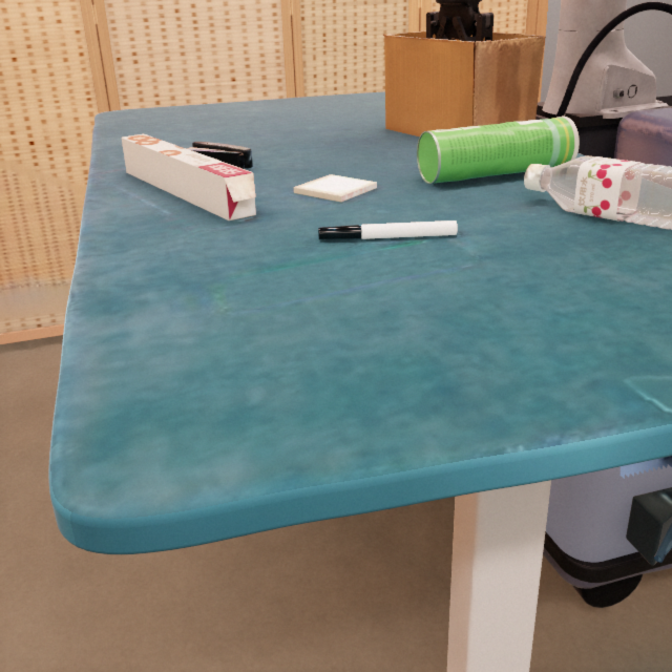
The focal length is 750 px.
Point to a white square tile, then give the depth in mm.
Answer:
[338, 184], 983 mm

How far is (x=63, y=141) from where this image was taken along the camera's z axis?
2036mm

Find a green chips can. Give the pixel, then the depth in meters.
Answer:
(503, 142), 0.984 meters

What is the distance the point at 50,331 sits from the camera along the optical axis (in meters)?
2.233

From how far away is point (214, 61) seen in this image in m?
2.049

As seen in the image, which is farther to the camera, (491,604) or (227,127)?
(227,127)

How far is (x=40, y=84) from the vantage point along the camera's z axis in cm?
196.2

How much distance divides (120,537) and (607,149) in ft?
4.000

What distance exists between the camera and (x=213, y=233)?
84.0cm

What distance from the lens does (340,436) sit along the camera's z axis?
0.469 metres

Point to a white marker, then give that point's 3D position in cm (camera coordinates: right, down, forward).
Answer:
(399,227), at (6.7, -11.5, 79.9)

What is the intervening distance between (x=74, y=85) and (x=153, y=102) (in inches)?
8.24

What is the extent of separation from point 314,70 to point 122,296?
160.1 centimetres

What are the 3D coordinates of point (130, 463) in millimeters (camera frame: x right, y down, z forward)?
(-123, 76, 450)

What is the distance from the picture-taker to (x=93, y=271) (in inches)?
29.32

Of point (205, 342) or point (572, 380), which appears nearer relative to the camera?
point (572, 380)

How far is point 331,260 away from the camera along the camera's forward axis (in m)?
0.750

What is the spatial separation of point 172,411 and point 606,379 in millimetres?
298

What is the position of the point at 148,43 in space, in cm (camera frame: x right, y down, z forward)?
(-50.0, -78.1, 201.0)

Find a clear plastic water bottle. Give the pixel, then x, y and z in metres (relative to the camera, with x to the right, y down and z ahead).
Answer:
[644, 192], at (0.325, -0.151, 0.793)

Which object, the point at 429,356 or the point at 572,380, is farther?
the point at 429,356
